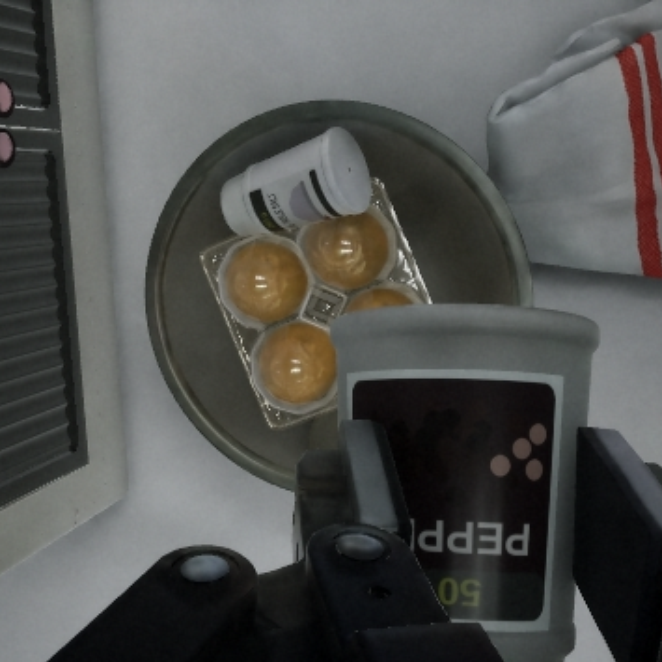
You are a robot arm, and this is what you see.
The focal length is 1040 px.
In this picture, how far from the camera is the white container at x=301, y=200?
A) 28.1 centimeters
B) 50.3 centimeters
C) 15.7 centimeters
B) 50.3 centimeters

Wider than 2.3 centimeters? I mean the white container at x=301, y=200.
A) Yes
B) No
A) Yes

